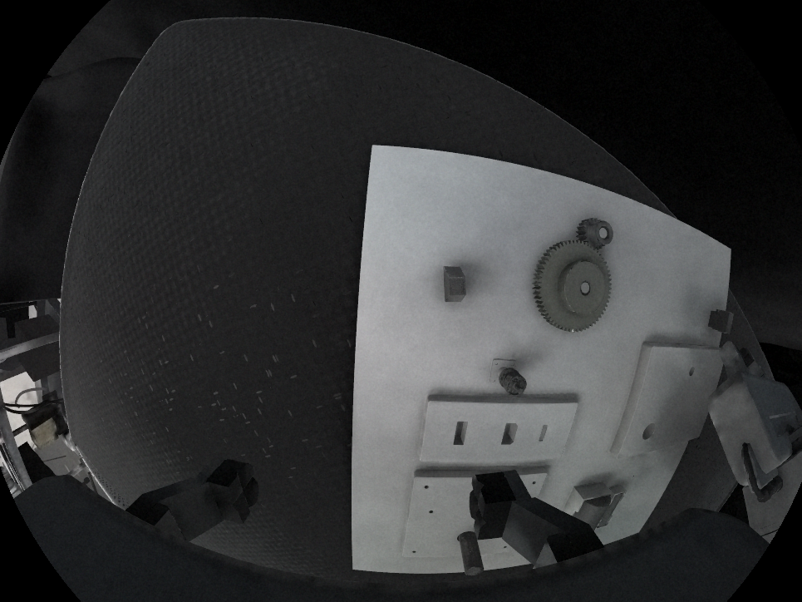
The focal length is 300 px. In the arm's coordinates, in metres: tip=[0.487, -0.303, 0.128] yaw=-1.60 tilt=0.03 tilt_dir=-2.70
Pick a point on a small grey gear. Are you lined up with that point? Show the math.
Small grey gear: pixel (592, 238)
Spot straight below the gripper: (378, 379)
Error right in the picture ≈ 0.141 m
Error up in the picture ≈ 0.096 m
Picture right, in the arm's axes = (cos(yaw), sin(yaw)) = (cos(-1.60), sin(-1.60)) = (-0.029, -1.000)
Picture up, in the arm's axes = (-sin(yaw), cos(yaw)) = (1.000, -0.029)
Move = error right × picture right + error up × picture up = 0.141 × (-0.029, -1.000) + 0.096 × (1.000, -0.029) = (0.092, -0.144) m
Goal = tip + move = (0.487, -0.303) + (0.092, -0.144) = (0.579, -0.447) m
Length of the move = √(0.092² + (-0.144)²) = 0.171 m
Lined up (within 0.02 m)? 0.171 ≥ 0.02, so no
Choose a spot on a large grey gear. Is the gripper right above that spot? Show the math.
Large grey gear: pixel (558, 305)
Spot straight below the gripper: (378, 379)
Error right in the picture ≈ 0.118 m
Error up in the picture ≈ 0.050 m
Picture right, in the arm's axes = (cos(yaw), sin(yaw)) = (cos(-1.60), sin(-1.60)) = (-0.029, -1.000)
Picture up, in the arm's axes = (-sin(yaw), cos(yaw)) = (1.000, -0.029)
Move = error right × picture right + error up × picture up = 0.118 × (-0.029, -1.000) + 0.050 × (1.000, -0.029) = (0.047, -0.119) m
Goal = tip + move = (0.487, -0.303) + (0.047, -0.119) = (0.534, -0.422) m
Length of the move = √(0.047² + (-0.119)²) = 0.128 m
Lined up (within 0.02 m)? 0.128 ≥ 0.02, so no
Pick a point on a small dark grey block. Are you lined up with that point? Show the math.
Small dark grey block: pixel (459, 292)
Spot straight below the gripper: (378, 379)
Error right in the picture ≈ 0.046 m
Error up in the picture ≈ 0.059 m
Picture right, in the arm's axes = (cos(yaw), sin(yaw)) = (cos(-1.60), sin(-1.60)) = (-0.029, -1.000)
Picture up, in the arm's axes = (-sin(yaw), cos(yaw)) = (1.000, -0.029)
Move = error right × picture right + error up × picture up = 0.046 × (-0.029, -1.000) + 0.059 × (1.000, -0.029) = (0.058, -0.048) m
Goal = tip + move = (0.487, -0.303) + (0.058, -0.048) = (0.545, -0.351) m
Length of the move = √(0.058² + (-0.048)²) = 0.075 m
Lined up (within 0.02 m)? 0.075 ≥ 0.02, so no
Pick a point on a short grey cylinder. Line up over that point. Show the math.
Short grey cylinder: pixel (467, 544)
Spot straight below the gripper: (378, 379)
Error right in the picture ≈ 0.069 m
Error up in the picture ≈ -0.150 m
Picture right, in the arm's axes = (cos(yaw), sin(yaw)) = (cos(-1.60), sin(-1.60)) = (-0.029, -1.000)
Picture up, in the arm's axes = (-sin(yaw), cos(yaw)) = (1.000, -0.029)
Move = error right × picture right + error up × picture up = 0.069 × (-0.029, -1.000) + (-0.150) × (1.000, -0.029) = (-0.152, -0.065) m
Goal = tip + move = (0.487, -0.303) + (-0.152, -0.065) = (0.335, -0.368) m
Length of the move = √((-0.152)² + (-0.065)²) = 0.165 m
Lined up before the move (within 0.02 m)? 0.165 ≥ 0.02, so no
